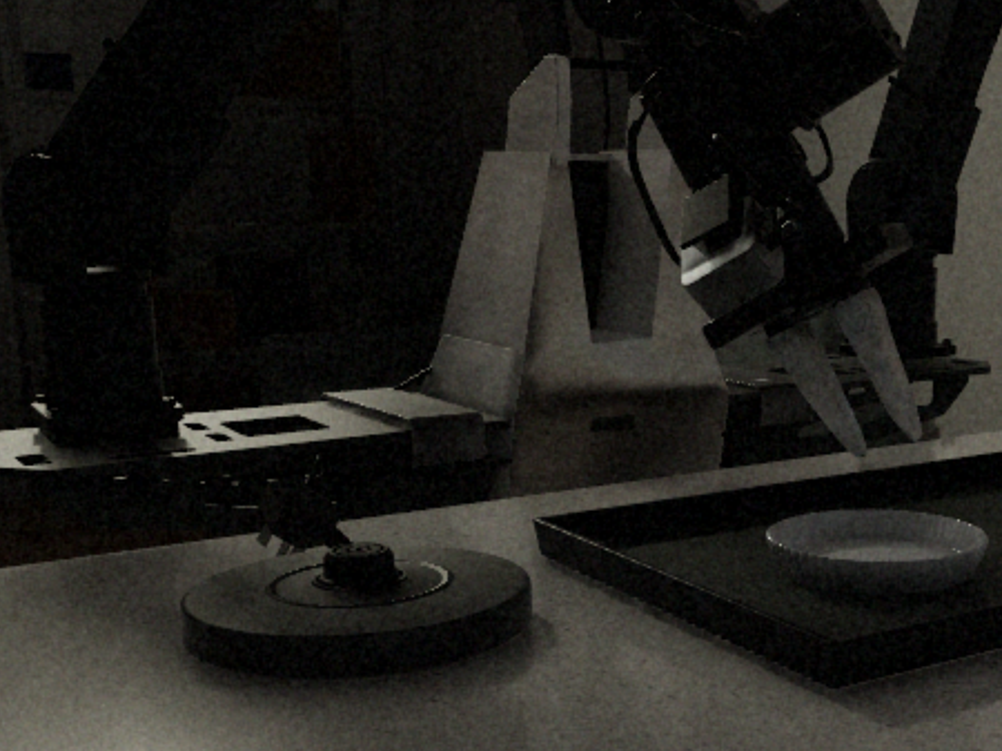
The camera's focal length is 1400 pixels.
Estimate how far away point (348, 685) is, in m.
0.513
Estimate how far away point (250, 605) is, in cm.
55.0
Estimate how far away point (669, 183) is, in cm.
102.0
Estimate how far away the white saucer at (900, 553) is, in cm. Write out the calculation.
True size ≈ 9.5 cm
Edge pixels: (770, 552), (983, 552)
Size in pixels = 983 - 770 = 213 px
Distance = focal length · true size / size in pixels = 1400 · 9.5 / 213 = 62.4 cm
